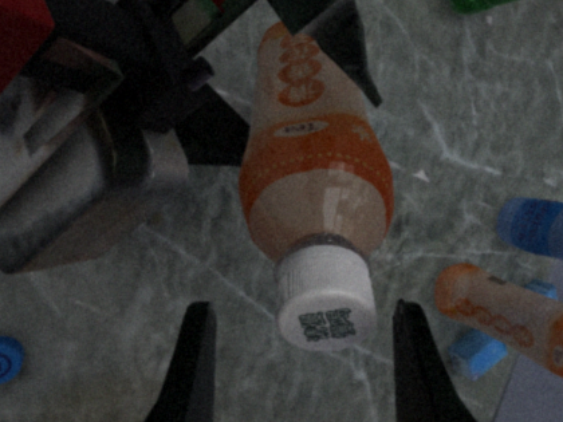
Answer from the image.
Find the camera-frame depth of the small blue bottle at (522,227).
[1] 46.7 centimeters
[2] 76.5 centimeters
1
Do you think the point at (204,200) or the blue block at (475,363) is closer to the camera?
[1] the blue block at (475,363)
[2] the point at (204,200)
2
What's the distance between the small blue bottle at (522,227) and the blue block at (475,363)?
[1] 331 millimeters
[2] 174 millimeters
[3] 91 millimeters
2
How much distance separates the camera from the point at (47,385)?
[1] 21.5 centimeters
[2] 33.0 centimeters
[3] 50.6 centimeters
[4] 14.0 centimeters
2
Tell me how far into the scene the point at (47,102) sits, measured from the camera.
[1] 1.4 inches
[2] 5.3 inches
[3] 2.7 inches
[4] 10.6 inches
3
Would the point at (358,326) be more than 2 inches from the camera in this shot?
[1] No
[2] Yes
2
